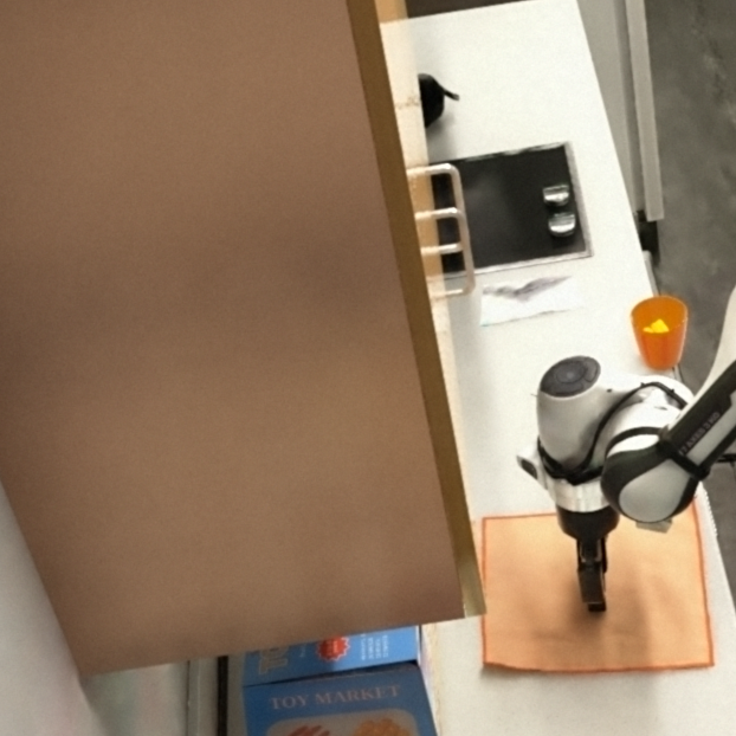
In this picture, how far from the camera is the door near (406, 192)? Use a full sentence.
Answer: Along the camera's viewing axis, the door near (406, 192) is 138 centimeters out.
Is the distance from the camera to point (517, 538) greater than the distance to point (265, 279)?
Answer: Yes
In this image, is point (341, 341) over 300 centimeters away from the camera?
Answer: No
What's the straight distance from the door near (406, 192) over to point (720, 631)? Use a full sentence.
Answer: distance from the door near (406, 192) to point (720, 631) is roughly 106 centimeters
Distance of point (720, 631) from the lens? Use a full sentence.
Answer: From the lens, point (720, 631) is about 226 centimeters away.
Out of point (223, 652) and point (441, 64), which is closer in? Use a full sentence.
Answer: Comparing how far point (223, 652) and point (441, 64) are from the camera, the nearer is point (223, 652).
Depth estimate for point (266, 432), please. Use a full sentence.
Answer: Relative to the camera, point (266, 432) sits at a depth of 152 centimeters.
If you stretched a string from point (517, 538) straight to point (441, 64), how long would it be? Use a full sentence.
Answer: Measured point to point, point (517, 538) and point (441, 64) are 116 centimeters apart.
